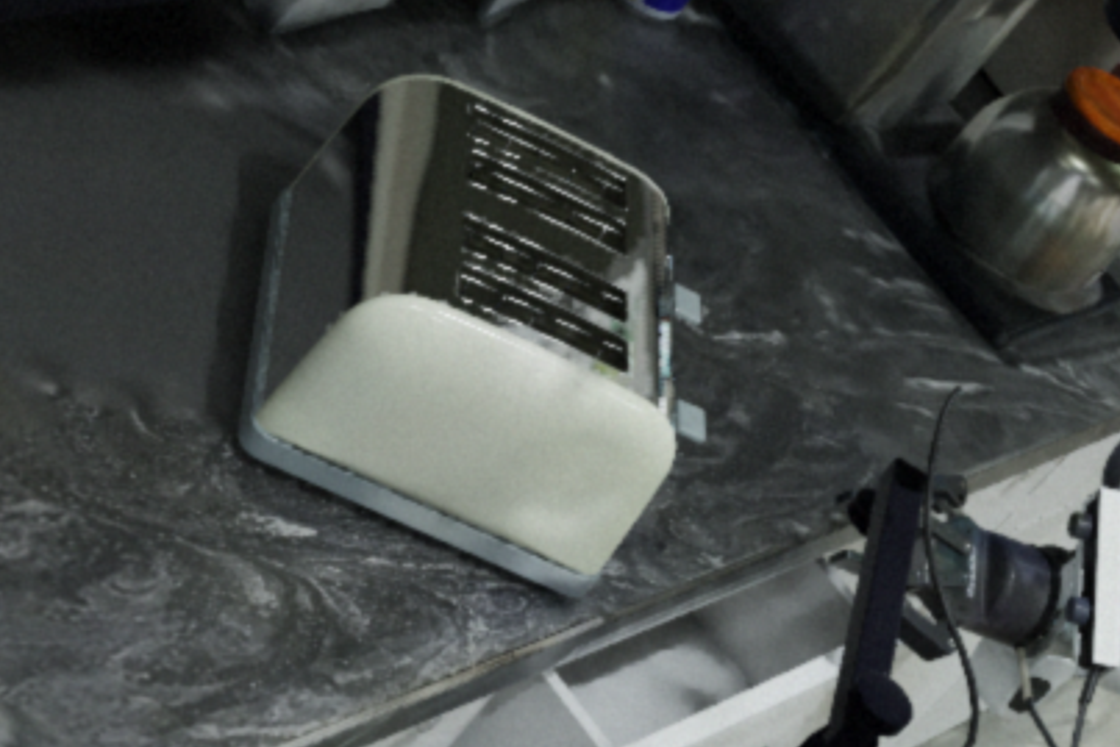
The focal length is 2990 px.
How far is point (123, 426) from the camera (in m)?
1.904
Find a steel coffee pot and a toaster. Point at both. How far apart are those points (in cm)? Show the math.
Steel coffee pot: at (1032, 220), depth ≈ 253.1 cm
Toaster: at (437, 248), depth ≈ 190.8 cm
Difference across the image ≈ 50.4 cm
Depth difference = 253.1 − 190.8 = 62.3 cm
Straight-line distance = √(difference across the image² + depth difference²) = √(50.4² + 62.3²) = 80.1 cm
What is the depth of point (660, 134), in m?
2.497
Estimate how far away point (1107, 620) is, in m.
2.091
